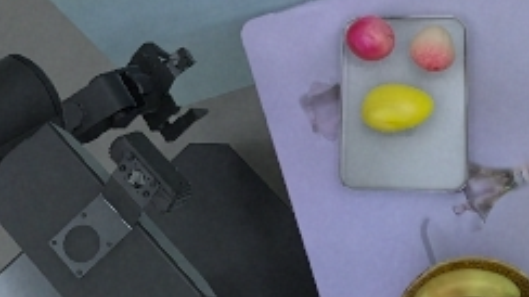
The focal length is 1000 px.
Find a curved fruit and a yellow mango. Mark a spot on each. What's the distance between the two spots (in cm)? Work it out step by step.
Curved fruit: at (454, 282), depth ≈ 156.6 cm
Yellow mango: at (402, 98), depth ≈ 163.5 cm
Difference across the image ≈ 29.8 cm
Depth difference = 163.5 − 156.6 = 6.9 cm
Distance = √(difference across the image² + depth difference²) = √(29.8² + 6.9²) = 30.6 cm
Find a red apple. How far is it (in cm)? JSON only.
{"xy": [363, 33], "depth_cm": 163.7}
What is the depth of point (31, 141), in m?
1.093
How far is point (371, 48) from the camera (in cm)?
163.6
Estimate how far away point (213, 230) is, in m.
2.186
